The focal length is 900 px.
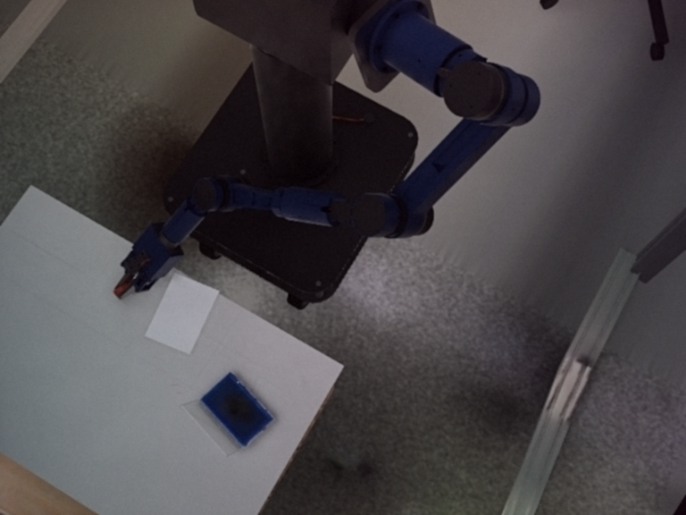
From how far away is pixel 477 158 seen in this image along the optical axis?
1.489 metres

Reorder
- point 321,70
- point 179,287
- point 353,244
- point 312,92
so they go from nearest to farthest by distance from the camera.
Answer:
point 321,70 < point 312,92 < point 179,287 < point 353,244

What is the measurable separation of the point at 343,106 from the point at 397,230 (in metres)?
0.835

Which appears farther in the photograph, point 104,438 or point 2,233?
point 2,233

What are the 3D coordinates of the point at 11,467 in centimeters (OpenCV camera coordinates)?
(-67.2, 42.4, 182.1)

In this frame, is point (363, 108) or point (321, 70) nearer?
point (321, 70)

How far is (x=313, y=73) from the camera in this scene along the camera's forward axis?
1599 millimetres

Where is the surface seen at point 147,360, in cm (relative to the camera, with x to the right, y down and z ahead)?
(-40.6, 21.5, 187.0)

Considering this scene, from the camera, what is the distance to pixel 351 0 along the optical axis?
57.08 inches

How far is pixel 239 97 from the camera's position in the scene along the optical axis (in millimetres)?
2292

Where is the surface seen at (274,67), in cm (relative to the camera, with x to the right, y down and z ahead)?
(-12.9, -35.7, 169.2)

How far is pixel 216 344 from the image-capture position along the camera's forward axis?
188.2 cm

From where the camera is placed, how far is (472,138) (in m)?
1.458

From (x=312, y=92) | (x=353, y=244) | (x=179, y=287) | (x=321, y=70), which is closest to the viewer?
(x=321, y=70)

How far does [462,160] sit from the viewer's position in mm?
1466

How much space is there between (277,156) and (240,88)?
0.293m

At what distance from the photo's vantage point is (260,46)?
162.2 cm

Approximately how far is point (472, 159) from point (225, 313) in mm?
685

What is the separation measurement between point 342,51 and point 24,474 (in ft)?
3.459

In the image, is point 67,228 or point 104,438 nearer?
point 104,438

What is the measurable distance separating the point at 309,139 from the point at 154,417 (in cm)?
68.4

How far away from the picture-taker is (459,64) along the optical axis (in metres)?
1.327

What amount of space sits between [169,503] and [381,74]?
3.070ft
